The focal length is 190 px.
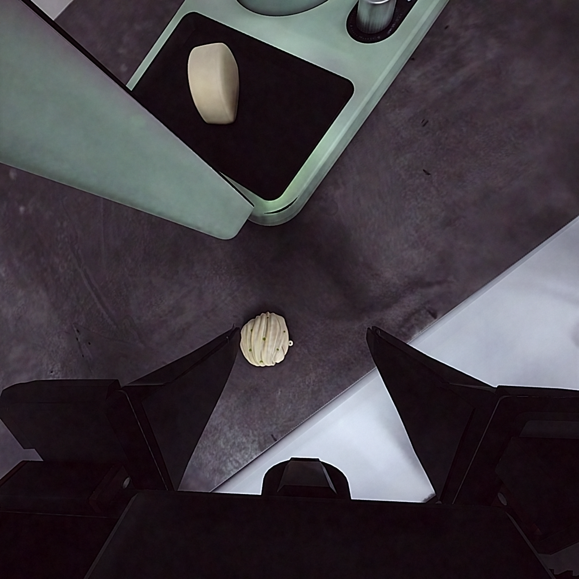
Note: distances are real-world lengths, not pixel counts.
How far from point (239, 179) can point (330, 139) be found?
3.81 inches

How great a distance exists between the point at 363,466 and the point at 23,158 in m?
0.299

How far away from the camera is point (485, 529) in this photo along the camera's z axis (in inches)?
0.99

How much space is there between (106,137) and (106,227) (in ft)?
1.035

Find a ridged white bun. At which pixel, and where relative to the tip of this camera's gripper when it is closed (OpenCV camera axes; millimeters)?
[272,345], offset (-26, 26, 68)

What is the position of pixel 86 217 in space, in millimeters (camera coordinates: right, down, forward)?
(-304, -107, 290)

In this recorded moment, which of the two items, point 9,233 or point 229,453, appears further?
point 9,233

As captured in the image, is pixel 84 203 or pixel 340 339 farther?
pixel 84 203

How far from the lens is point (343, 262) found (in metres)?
0.226

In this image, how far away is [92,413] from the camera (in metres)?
0.046

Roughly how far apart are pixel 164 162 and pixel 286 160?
0.523 ft

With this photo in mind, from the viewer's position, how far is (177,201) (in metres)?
0.086

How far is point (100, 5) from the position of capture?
1.081ft

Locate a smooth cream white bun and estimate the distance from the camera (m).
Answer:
[220, 66], 0.171 m

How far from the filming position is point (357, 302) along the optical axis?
21.9cm

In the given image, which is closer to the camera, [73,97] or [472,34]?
[73,97]

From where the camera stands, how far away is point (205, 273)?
0.251 metres

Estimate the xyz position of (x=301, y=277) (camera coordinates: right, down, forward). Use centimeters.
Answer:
(1.5, -1.4, 23.2)

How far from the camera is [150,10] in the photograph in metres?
0.311
